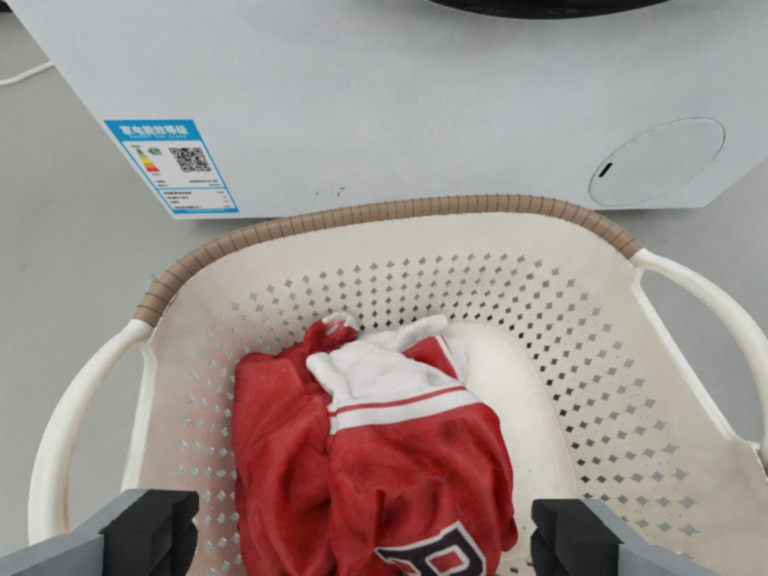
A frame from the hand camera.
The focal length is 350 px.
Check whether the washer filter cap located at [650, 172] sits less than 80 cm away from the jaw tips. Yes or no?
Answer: yes
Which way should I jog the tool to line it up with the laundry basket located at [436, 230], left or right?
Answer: right
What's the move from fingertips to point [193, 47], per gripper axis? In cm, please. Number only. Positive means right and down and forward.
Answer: -11.5, -21.3, 14.1
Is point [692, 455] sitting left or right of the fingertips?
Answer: right
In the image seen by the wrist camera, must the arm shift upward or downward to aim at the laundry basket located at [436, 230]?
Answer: up
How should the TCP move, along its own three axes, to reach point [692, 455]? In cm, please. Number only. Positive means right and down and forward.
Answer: 17.1, 3.2, 9.8
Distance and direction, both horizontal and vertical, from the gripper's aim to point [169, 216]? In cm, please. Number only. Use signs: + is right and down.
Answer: -24.0, -14.5
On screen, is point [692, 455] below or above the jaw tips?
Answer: above
